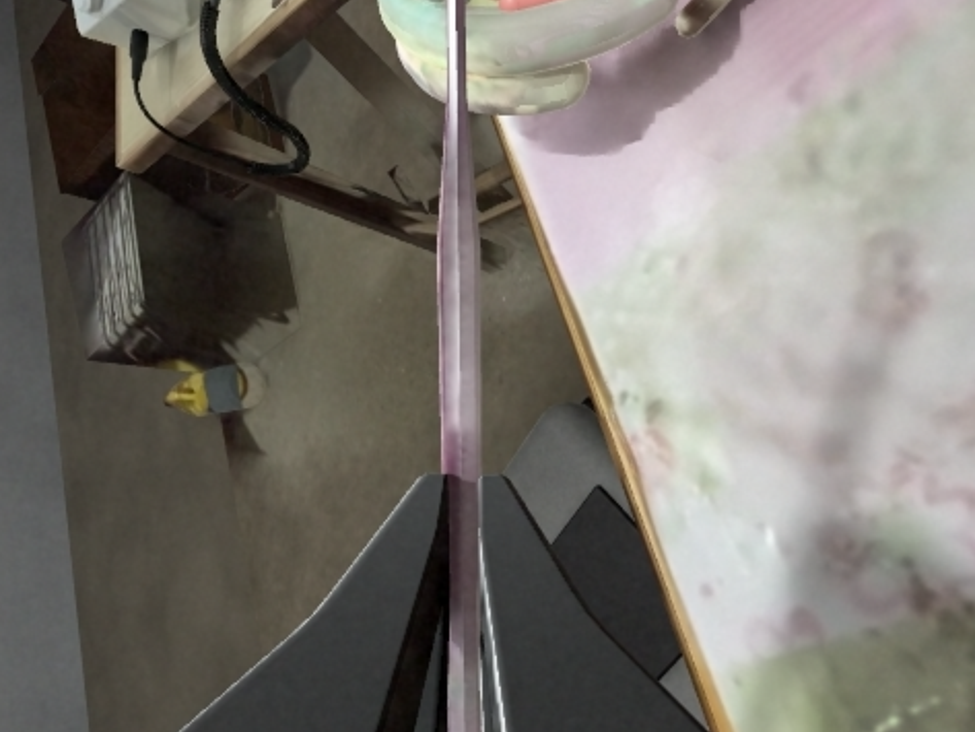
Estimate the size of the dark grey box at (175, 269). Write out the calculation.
True size ≈ 47.4 cm
Edges: (72, 290), (286, 248)
Size in pixels = √((286 − 72)² + (290 − 248)²) = 218 px
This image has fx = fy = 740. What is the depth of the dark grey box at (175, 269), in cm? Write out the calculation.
Depth = focal length × true size / size in pixels = 740 × 47.4 / 218 = 160.9 cm
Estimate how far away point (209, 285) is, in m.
1.520
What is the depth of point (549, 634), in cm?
5.0
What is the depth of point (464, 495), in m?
0.086
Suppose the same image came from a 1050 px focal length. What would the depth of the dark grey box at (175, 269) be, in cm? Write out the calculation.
Depth = focal length × true size / size in pixels = 1050 × 47.4 / 218 = 228.3 cm
